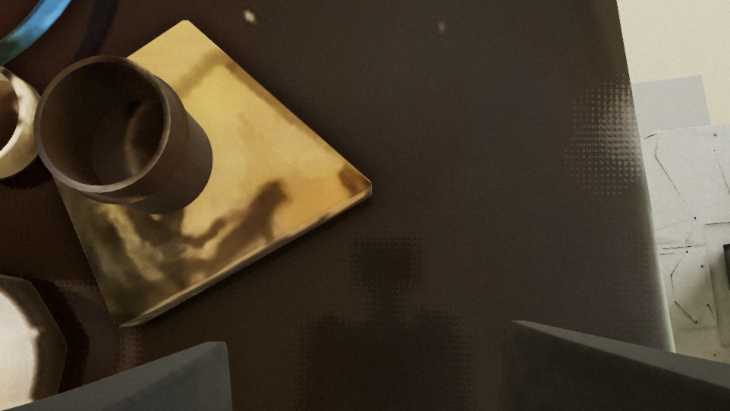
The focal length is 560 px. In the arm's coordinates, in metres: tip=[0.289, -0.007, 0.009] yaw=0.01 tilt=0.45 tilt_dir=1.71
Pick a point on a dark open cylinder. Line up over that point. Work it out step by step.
Dark open cylinder: pixel (113, 102)
Where the gripper would land: (370, 336)
Offset right in the picture ≈ -0.066 m
Offset up in the picture ≈ 0.063 m
Picture right, in the arm's axes = (cos(yaw), sin(yaw)) = (cos(0.01), sin(0.01)) = (1.000, 0.010)
Picture up, in the arm's axes = (-sin(yaw), cos(yaw)) = (-0.010, 1.000)
Move = offset right × picture right + offset up × picture up = -0.066 × (1.000, 0.010) + 0.063 × (-0.010, 1.000) = (-0.067, 0.062) m
Target = tip + move = (0.289, -0.007) + (-0.067, 0.062) = (0.222, 0.055) m
Length of the move = √((-0.067)² + 0.062²) = 0.091 m
Lined up to begin with (within 0.02 m)? 0.091 ≥ 0.02, so no
